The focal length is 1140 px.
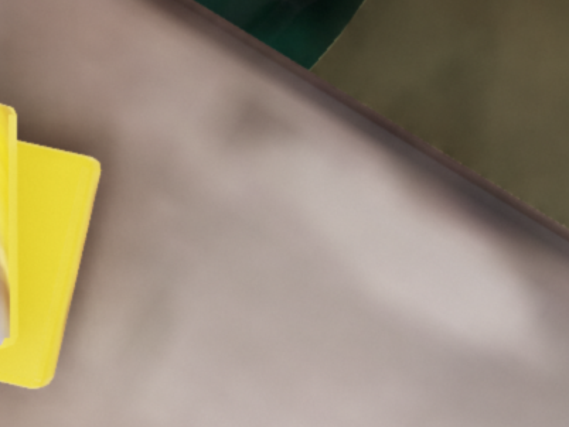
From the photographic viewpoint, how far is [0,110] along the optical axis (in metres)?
0.19

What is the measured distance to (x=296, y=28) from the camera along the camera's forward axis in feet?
2.34

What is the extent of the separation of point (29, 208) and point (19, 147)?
10 millimetres

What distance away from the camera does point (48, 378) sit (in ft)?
0.64

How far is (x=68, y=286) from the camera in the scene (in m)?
0.20

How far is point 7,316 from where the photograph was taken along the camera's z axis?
0.617 feet

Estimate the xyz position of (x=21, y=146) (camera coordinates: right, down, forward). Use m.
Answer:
(-0.044, -0.011, 0.195)

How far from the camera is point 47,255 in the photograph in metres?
0.19

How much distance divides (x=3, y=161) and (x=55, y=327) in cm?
2.9

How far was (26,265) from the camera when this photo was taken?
19.4 centimetres

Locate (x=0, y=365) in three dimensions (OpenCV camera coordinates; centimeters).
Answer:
(-4.7, 2.5, 19.4)

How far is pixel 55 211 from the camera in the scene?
0.636 ft

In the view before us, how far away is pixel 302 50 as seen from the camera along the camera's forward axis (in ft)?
2.36

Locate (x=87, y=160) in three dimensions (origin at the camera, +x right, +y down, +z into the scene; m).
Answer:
(-0.033, -0.009, 0.194)
